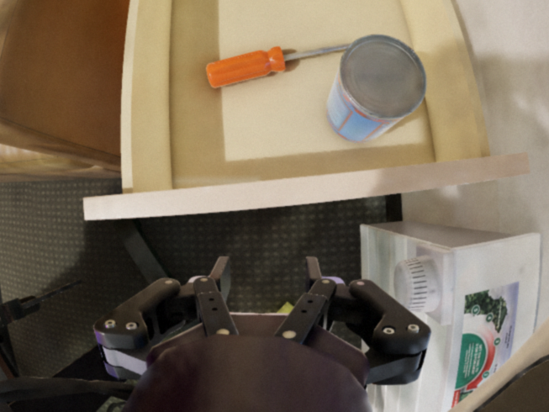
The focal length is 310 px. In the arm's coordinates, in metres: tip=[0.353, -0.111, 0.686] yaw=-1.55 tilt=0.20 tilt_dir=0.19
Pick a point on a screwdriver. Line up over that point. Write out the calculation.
Screwdriver: at (254, 68)
Spot straight below the gripper: (284, 218)
Offset right in the picture ≈ -0.023 m
Offset up in the picture ≈ 0.190 m
Picture right, in the arm's axes = (cos(yaw), sin(yaw)) = (cos(-1.55), sin(-1.55)) = (0.021, -1.000)
Picture up, in the arm's axes = (-sin(yaw), cos(yaw)) = (1.000, 0.021)
Move = offset right · picture right + offset up · picture up = -0.023 · (0.021, -1.000) + 0.190 · (1.000, 0.021) = (0.190, 0.027) m
New position = tip + move = (0.353, -0.111) + (0.190, 0.027) = (0.543, -0.084) m
Length of the move = √(0.190² + 0.027²) = 0.192 m
Lined up to begin with (within 0.02 m)? 0.192 ≥ 0.02, so no
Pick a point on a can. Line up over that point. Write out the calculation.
Can: at (395, 75)
Spot straight below the gripper: (284, 218)
Offset right in the picture ≈ 0.102 m
Offset up in the picture ≈ 0.148 m
Picture right, in the arm's axes = (cos(yaw), sin(yaw)) = (cos(-1.55), sin(-1.55)) = (0.021, -1.000)
Picture up, in the arm's axes = (-sin(yaw), cos(yaw)) = (1.000, 0.021)
Move = offset right · picture right + offset up · picture up = 0.102 · (0.021, -1.000) + 0.148 · (1.000, 0.021) = (0.150, -0.099) m
New position = tip + move = (0.353, -0.111) + (0.150, -0.099) = (0.503, -0.210) m
Length of the move = √(0.150² + (-0.099)²) = 0.180 m
Lined up to begin with (within 0.02 m)? 0.180 ≥ 0.02, so no
